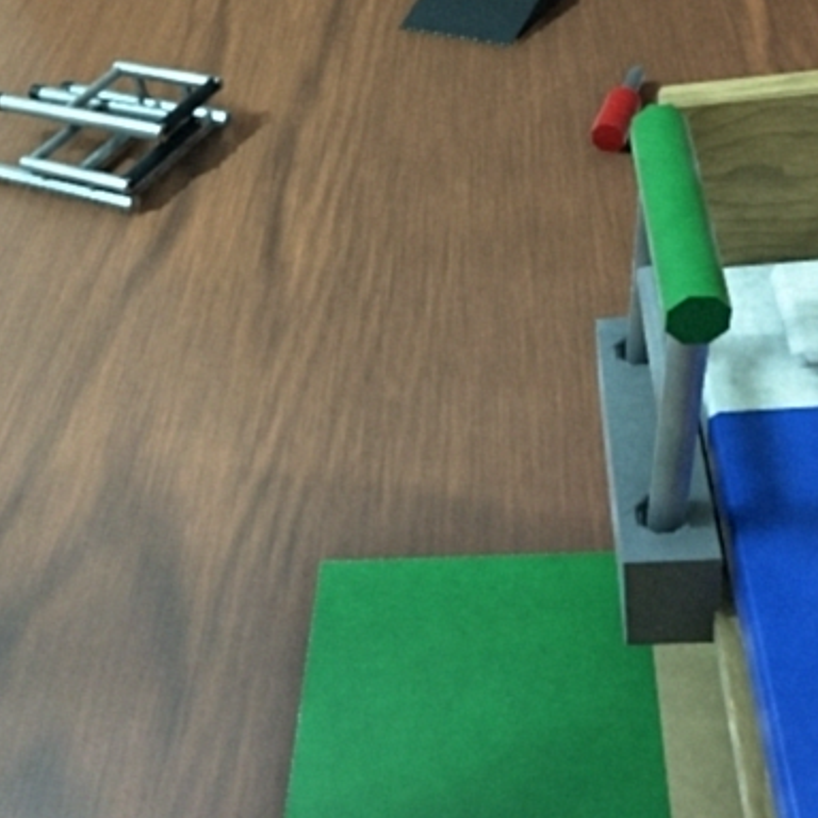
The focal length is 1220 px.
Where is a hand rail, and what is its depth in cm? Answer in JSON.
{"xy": [684, 256], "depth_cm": 21.0}
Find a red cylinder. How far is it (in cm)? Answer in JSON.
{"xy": [620, 113], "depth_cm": 47.6}
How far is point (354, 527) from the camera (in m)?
0.356
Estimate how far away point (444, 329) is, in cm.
41.6
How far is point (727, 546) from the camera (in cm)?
25.1
